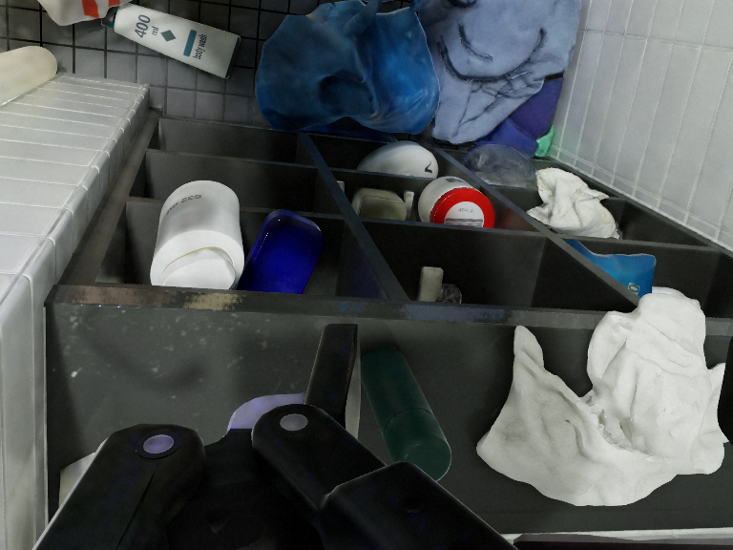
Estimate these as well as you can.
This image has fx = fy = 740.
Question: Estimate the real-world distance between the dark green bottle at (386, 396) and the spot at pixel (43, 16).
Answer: About 1077 mm

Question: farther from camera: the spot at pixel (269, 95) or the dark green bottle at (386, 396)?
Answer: The spot at pixel (269, 95)

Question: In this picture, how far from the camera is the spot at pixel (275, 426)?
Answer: About 109 mm

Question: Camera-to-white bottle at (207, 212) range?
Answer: About 686 mm

